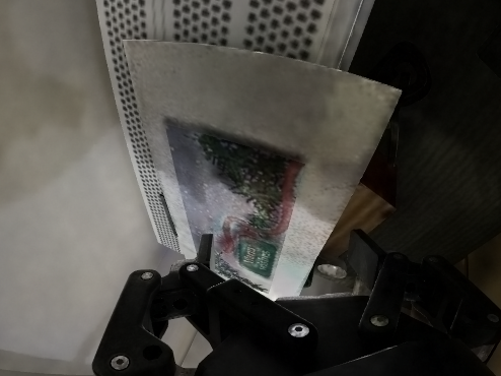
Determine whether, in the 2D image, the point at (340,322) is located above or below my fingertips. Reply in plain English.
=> In the 2D image, the point at (340,322) is below the fingertips.
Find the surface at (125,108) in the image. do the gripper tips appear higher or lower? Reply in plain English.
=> The gripper tips are lower in the image.
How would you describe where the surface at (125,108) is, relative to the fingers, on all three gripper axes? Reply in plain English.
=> To land the fingertips on the surface at (125,108), translate the gripper 9 centimetres left, 8 centimetres up and 1 centimetre forward.
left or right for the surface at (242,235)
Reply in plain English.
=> Relative to the end effector, the surface at (242,235) falls on the left.
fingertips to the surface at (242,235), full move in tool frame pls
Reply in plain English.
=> In the tool frame, the offset from the fingertips to the surface at (242,235) is 2 centimetres left, 1 centimetre down and 3 centimetres forward.
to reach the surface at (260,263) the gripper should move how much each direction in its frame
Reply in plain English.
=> The arm brings its fingertips to the surface at (260,263) by translating the gripper 1 centimetre left, 5 centimetres down and 5 centimetres forward.
